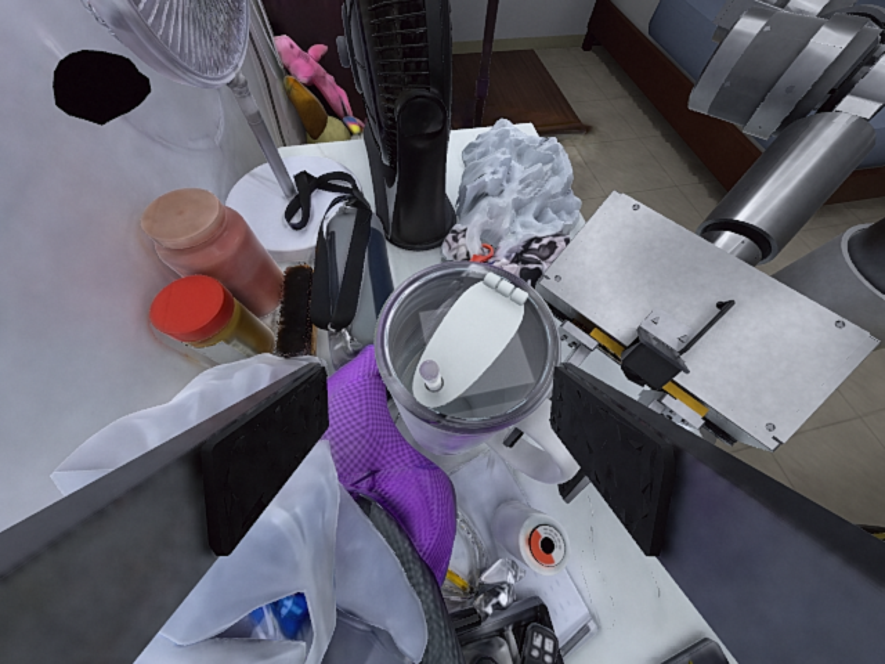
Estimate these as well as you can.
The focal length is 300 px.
1. depth from camera for the white roll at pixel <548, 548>
Report lengths in inches. Just the number.
10.0
2. depth from camera for the tumbler at pixel <498, 332>
Report lengths in inches. Just the number.
6.6
3. depth from camera for the surface at <661, 230>
Report lengths in inches. Just the number.
7.8
4. depth from camera for the surface at <392, 132>
Report lengths in inches. Just the number.
15.1
5. depth from camera for the surface at <228, 382>
Report lengths in inches. Just the number.
11.2
